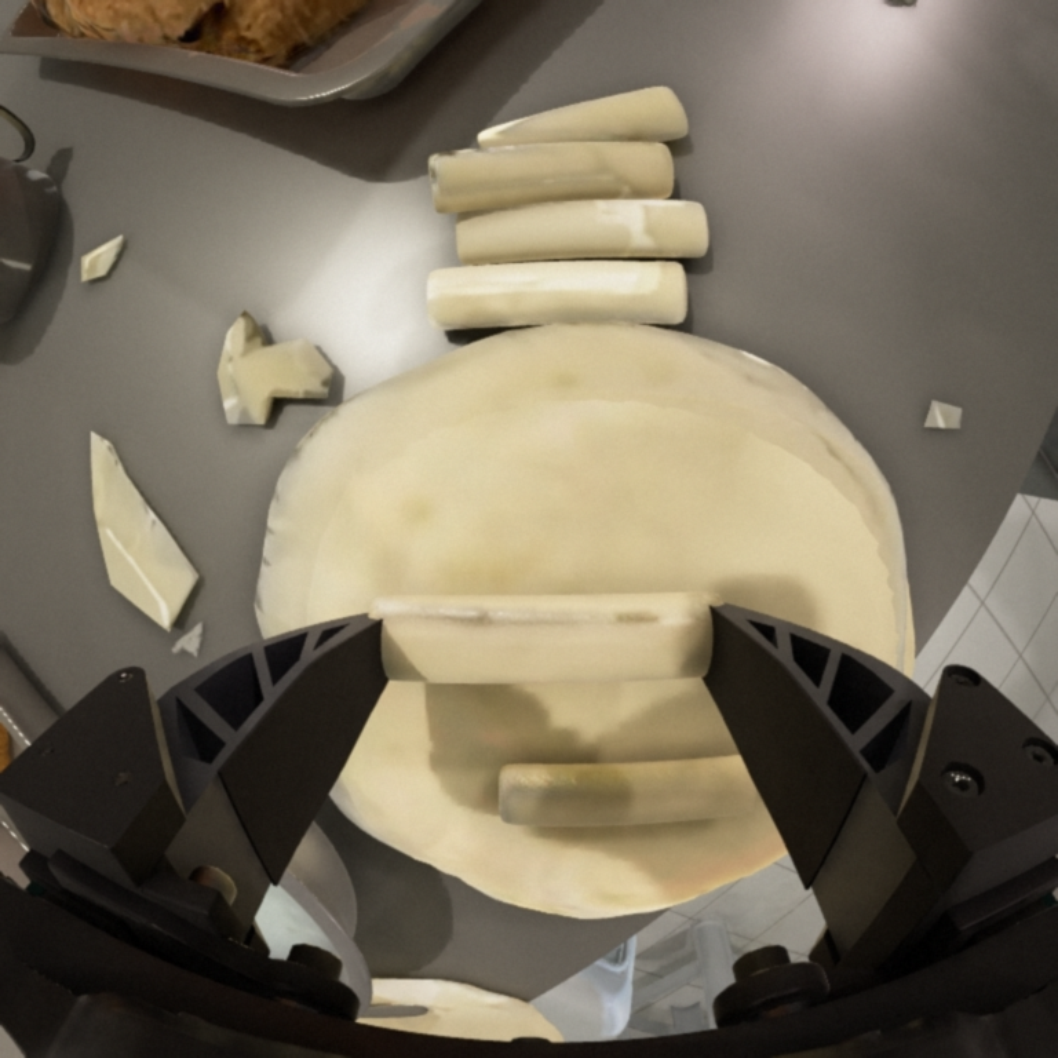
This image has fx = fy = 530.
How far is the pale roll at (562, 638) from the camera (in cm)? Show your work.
Actual span ≈ 7.1 cm
Edges: (381, 640), (712, 637)
Span in the image = sqrt((712 - 381)^2 + (640 - 637)^2) = 331 px
Distance = focal length * actual span / span in the image = 530 * 7.1 / 331 = 11.4 cm
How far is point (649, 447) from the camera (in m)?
0.14
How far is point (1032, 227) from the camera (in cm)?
13.9
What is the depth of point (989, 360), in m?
0.15
